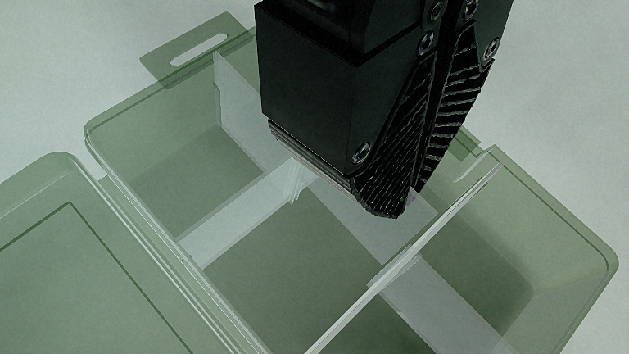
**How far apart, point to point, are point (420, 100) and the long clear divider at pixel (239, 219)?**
It's about 9.3 cm.

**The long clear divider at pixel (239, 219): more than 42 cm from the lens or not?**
Nope.

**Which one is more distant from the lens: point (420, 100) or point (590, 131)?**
Point (590, 131) is the farther one.

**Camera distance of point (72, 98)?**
Its depth is about 21.7 cm.

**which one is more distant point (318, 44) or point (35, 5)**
Looks like point (35, 5).

